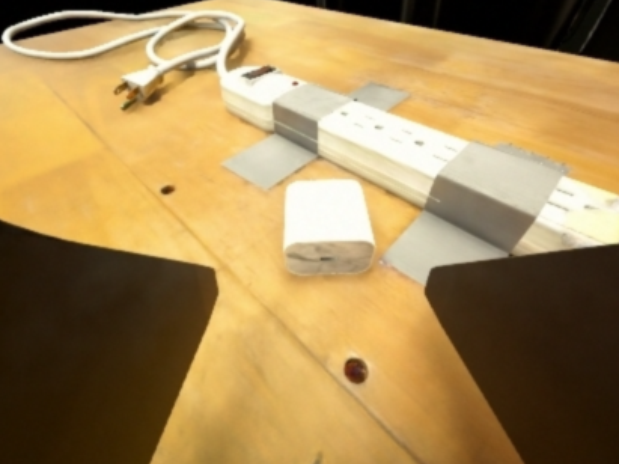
Q1. Which is nearest the camera out of the white power strip at (404, 172) and the white power cord at (136, 86)?
A: the white power cord
B: the white power strip
A1. B

Q2. What distance separates the white power cord at (136, 86) from the surface at (246, 335)?
A: 26.0 cm
B: 15.0 cm
C: 8.6 cm
A2. A

Q3. Does the duct tape at (472, 195) lie farther from the camera than the surface at (277, 351)?
A: Yes
B: No
A3. A

Q4. Camera distance of the surface at (384, 155)?
A: 11.2 cm
B: 17.0 cm
A4. B

Q5. Tell me which of the surface at (235, 67) and the surface at (246, 335) is more distant from the lens.
A: the surface at (246, 335)
B: the surface at (235, 67)
A5. B

